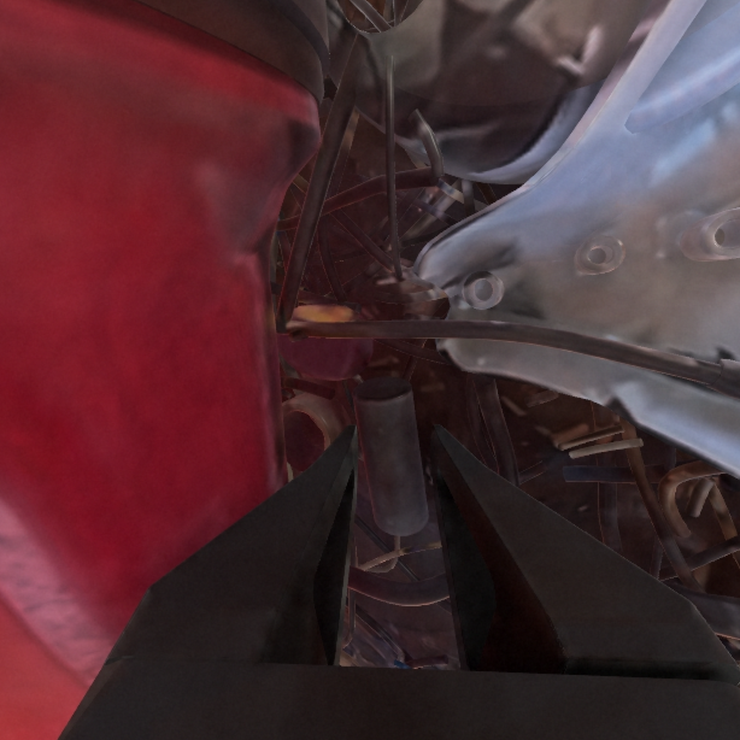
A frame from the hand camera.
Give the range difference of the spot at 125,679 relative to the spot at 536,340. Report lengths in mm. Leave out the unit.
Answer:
-36
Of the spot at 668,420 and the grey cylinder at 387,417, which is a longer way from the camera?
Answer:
grey cylinder at 387,417
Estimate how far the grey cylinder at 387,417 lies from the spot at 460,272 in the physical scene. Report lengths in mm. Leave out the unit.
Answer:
54
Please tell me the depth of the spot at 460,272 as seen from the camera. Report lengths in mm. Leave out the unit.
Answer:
82
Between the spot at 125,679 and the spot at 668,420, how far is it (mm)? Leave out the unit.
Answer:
95
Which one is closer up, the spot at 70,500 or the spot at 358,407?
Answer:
spot at 70,500
